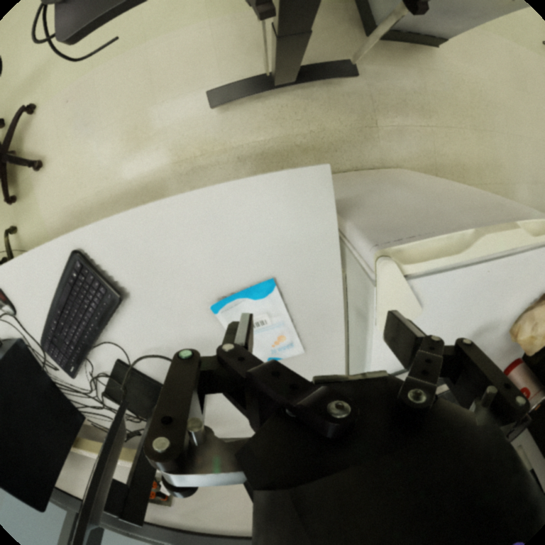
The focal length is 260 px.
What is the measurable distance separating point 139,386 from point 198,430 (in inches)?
26.99

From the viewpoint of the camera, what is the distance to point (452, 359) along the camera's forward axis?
0.10 meters

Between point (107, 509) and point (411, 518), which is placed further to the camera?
point (107, 509)

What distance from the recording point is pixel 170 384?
0.08 meters

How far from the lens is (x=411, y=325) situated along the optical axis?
0.418 feet

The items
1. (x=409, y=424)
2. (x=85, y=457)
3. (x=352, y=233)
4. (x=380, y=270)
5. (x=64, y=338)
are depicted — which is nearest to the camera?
(x=409, y=424)

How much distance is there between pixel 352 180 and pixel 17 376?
4.339 feet

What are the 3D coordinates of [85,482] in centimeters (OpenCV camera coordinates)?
(-72.3, 81.4, 55.4)

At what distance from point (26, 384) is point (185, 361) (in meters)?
0.97

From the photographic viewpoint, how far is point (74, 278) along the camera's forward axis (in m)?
0.43

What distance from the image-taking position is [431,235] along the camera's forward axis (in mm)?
311

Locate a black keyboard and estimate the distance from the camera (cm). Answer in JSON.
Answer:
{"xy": [86, 286], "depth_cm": 44.1}

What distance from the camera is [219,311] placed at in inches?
18.59

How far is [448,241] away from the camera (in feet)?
1.03

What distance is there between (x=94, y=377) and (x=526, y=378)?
3.848 ft

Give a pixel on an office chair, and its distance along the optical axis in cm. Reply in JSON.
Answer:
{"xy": [12, 159], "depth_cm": 76.0}

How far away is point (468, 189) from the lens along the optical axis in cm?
52.5

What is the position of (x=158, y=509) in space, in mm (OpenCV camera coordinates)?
(-364, 757, 509)

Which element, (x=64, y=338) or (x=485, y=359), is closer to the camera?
(x=485, y=359)
